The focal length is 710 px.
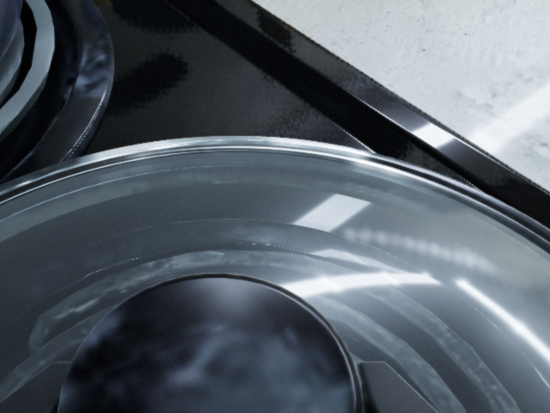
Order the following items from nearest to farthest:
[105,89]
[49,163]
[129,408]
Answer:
[129,408] → [49,163] → [105,89]

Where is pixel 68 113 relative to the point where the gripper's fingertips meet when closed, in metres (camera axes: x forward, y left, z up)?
(0.155, 0.066, 0.062)

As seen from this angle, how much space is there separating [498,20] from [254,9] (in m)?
0.168

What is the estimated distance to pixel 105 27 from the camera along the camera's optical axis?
0.985 ft

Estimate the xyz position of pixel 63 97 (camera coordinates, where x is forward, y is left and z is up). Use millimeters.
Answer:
(285, 85, 44)

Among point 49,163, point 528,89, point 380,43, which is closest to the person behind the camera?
point 49,163

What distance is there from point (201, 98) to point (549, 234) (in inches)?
5.89

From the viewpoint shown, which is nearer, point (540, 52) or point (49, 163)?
point (49, 163)

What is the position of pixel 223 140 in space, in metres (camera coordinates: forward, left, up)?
(0.189, 0.014, 0.018)

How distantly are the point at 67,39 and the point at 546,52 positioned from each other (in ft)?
0.805

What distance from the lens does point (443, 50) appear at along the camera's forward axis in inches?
15.00

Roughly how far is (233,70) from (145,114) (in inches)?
1.66

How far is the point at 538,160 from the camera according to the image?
12.73 inches

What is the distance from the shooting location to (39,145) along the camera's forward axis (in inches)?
9.75

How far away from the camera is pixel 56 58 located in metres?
0.312

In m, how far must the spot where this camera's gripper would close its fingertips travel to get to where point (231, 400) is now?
0.022

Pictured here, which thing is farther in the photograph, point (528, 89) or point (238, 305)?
point (528, 89)

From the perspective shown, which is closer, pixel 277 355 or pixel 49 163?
pixel 277 355

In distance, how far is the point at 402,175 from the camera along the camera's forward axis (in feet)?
0.586

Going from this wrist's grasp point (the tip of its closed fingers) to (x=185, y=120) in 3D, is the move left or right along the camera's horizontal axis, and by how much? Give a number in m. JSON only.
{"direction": "left", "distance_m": 0.023}

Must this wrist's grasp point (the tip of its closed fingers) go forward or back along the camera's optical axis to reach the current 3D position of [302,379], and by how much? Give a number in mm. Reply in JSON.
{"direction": "back", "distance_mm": 18}

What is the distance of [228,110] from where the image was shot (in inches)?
10.64

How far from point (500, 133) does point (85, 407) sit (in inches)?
11.34

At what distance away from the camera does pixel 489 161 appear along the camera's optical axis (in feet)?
0.785

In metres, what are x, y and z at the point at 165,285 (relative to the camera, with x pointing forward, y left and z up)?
(0.097, 0.015, -0.011)

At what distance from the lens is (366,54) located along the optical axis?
378mm
